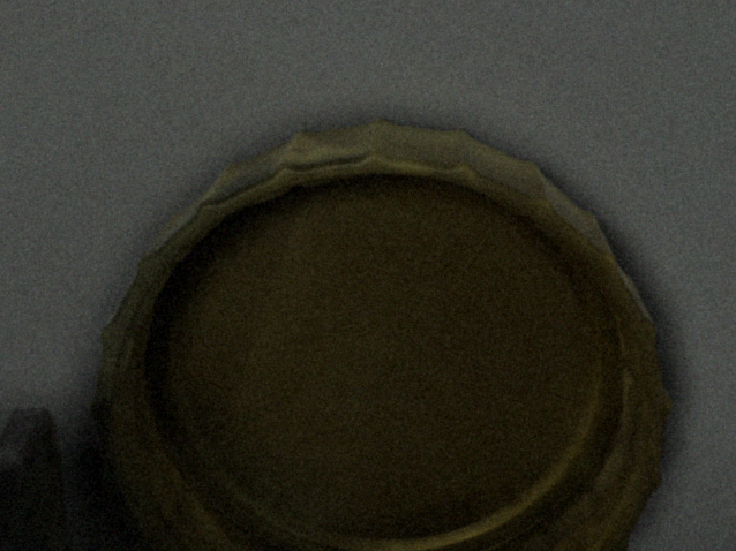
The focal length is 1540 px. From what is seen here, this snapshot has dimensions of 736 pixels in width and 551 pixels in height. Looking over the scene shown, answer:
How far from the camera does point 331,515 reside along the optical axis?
124 mm

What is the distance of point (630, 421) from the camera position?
0.371 ft

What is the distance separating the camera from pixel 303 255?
0.116 m

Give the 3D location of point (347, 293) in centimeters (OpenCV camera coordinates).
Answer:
(-0.2, 0.1, 11.7)

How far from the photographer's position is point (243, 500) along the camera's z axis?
0.405 feet

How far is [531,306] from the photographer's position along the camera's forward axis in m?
0.116

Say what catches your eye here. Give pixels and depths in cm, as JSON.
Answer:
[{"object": "small disc", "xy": [435, 332], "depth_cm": 11.8}]

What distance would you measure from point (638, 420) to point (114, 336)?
1.47 inches

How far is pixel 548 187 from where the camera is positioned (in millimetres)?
109

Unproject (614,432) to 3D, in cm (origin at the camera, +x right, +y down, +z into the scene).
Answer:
(1.9, 1.2, 11.9)

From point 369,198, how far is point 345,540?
29 mm

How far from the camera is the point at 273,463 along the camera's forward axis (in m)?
0.122

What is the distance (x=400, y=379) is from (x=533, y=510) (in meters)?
0.016

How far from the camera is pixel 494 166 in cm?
10.6

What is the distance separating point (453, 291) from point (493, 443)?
13mm
